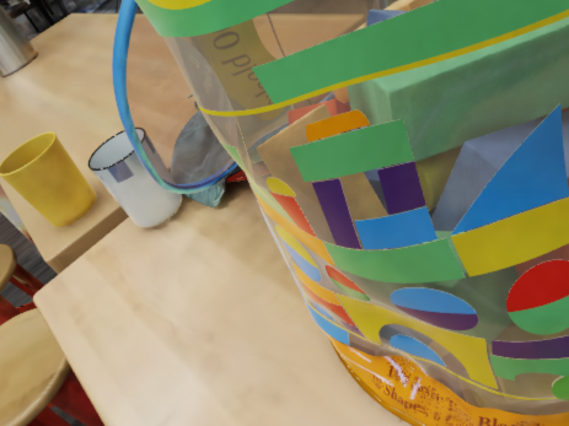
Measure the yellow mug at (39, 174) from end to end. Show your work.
Real size: about 12.8 cm
Endpoints: (20, 145), (72, 222)
Size in pixels = sqrt((72 - 20)^2 + (222 - 145)^2) = 93 px
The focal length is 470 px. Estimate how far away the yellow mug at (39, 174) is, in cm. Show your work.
Depth = focal length * real size / size in pixels = 470 * 12.8 / 93 = 64.7 cm
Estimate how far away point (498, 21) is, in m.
0.11
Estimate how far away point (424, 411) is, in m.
0.28
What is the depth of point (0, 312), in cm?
135.4
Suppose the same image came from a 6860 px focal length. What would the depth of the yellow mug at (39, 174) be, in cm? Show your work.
Depth = focal length * real size / size in pixels = 6860 * 12.8 / 93 = 944.2 cm
